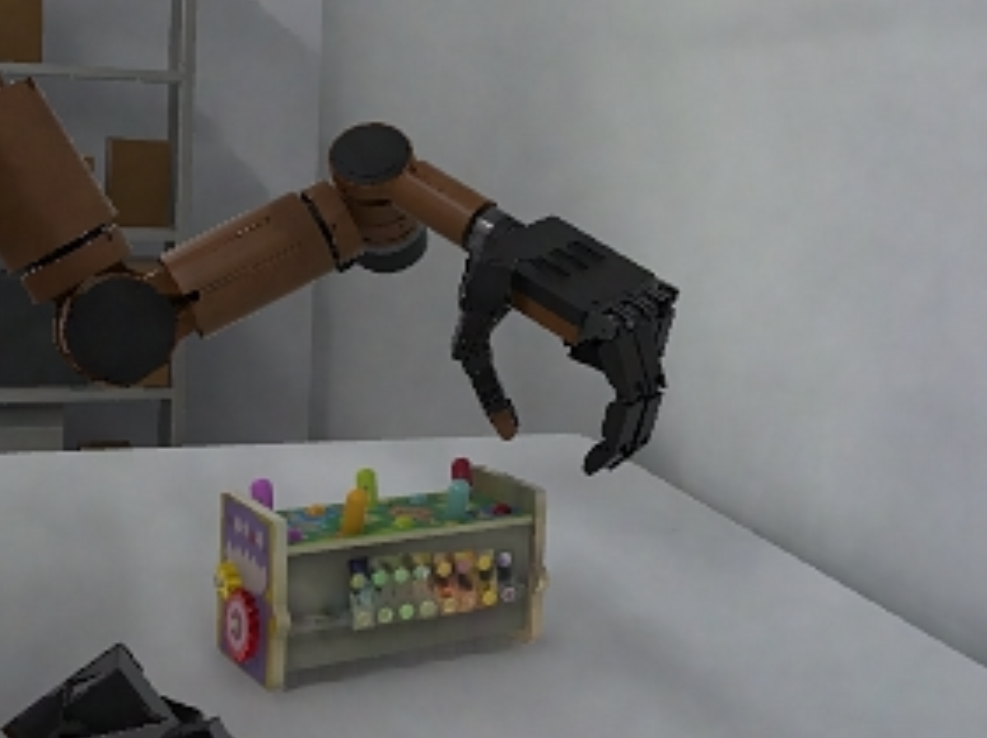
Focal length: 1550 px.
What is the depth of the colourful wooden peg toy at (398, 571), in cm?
127.0
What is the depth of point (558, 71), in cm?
258.2
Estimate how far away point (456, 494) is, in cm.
128.9
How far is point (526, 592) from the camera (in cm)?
133.1
